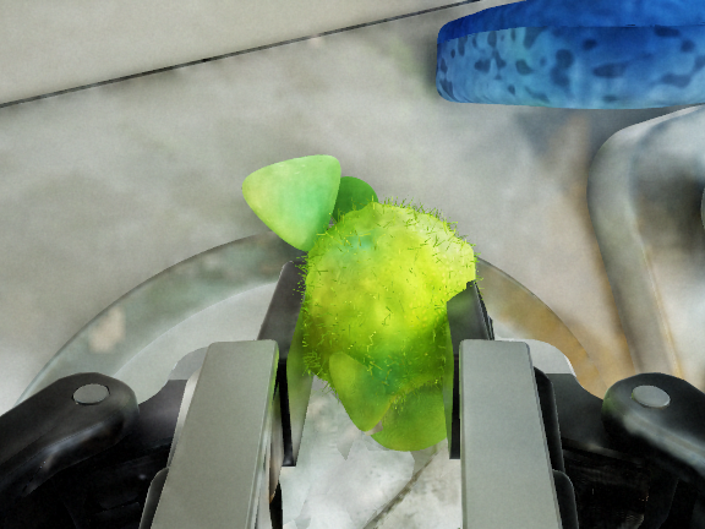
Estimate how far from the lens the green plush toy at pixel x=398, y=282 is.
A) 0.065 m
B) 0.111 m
B)
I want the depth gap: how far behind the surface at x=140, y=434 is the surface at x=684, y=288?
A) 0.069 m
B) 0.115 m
A)
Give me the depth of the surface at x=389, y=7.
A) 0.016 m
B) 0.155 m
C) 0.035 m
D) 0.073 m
B)
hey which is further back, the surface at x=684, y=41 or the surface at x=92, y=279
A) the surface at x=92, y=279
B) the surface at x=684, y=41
A)
